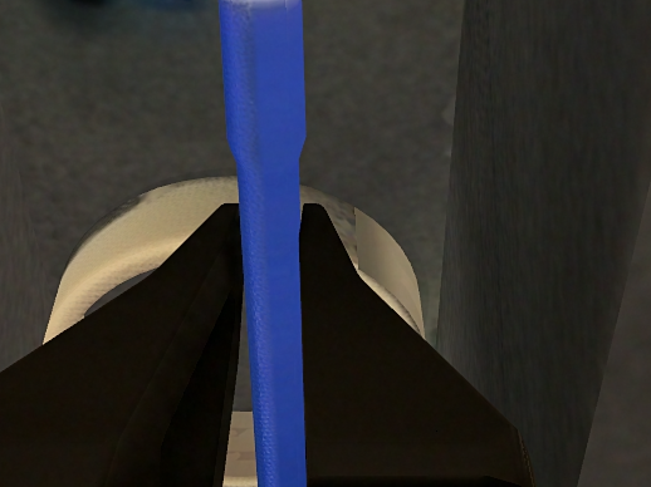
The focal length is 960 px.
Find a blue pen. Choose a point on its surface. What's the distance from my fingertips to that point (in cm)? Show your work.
Where the fingertips would meet: pixel (273, 234), depth ≈ 16.0 cm
Blue pen: pixel (270, 136), depth ≈ 13.8 cm
Ahead = object depth - fingertip depth = 13.8 - 16.0 = -2.2 cm
Right of the fingertips ≈ 0.1 cm
Down from the fingertips ≈ -1.7 cm
Distance = sqrt(ahead^2 + right^2 + down^2) = sqrt((-2.2)^2 + 0.1^2 + (-1.7)^2) = 2.8 cm
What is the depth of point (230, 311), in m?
0.15
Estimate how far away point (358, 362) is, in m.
0.10
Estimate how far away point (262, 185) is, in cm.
14.4
